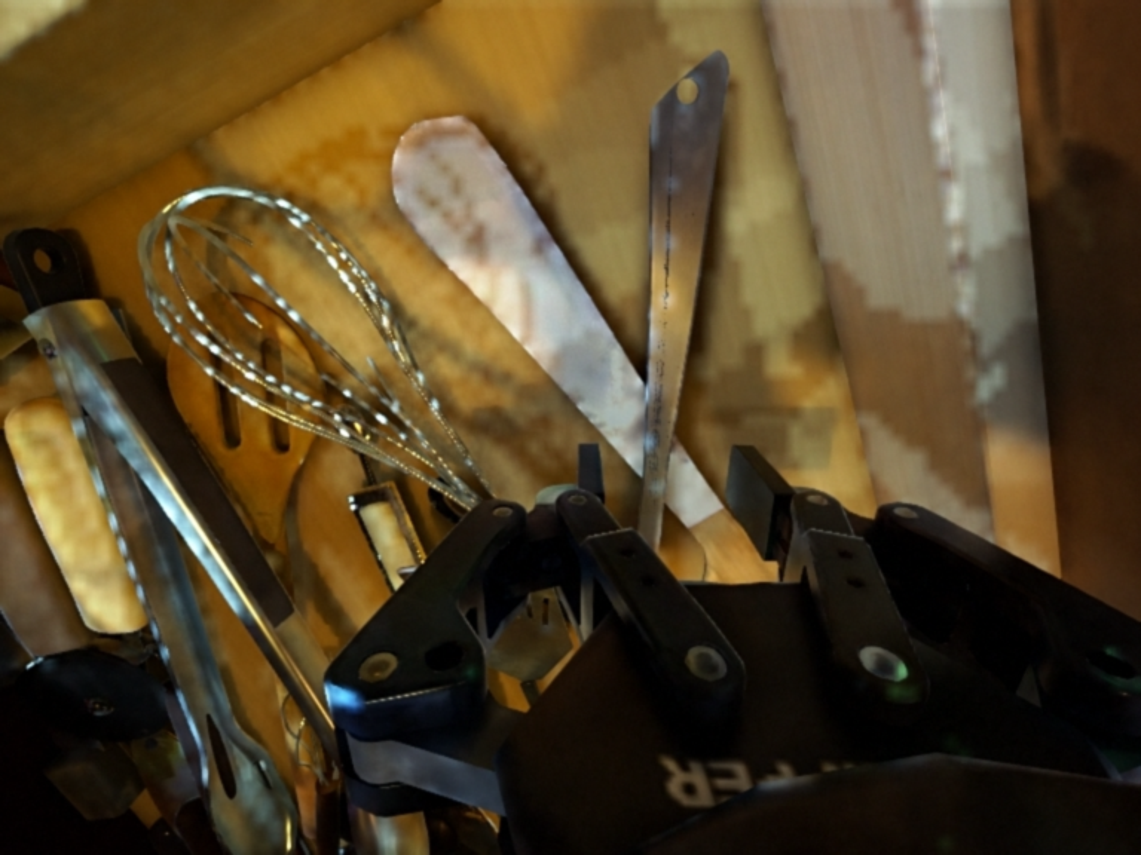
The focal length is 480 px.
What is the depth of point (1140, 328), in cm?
9.5
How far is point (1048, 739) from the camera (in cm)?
6.6
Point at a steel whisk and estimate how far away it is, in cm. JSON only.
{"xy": [228, 190], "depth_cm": 13.8}
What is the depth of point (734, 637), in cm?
8.2
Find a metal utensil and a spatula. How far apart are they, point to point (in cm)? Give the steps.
Metal utensil: at (684, 221), depth ≈ 16.6 cm
Spatula: at (473, 215), depth ≈ 16.6 cm
Difference in the image plane ≈ 7.3 cm
Depth difference = 16.6 − 16.6 = 0.0 cm
Straight-line distance = √(difference in the image plane² + depth difference²) = √(7.3² + 0.0²) = 7.3 cm
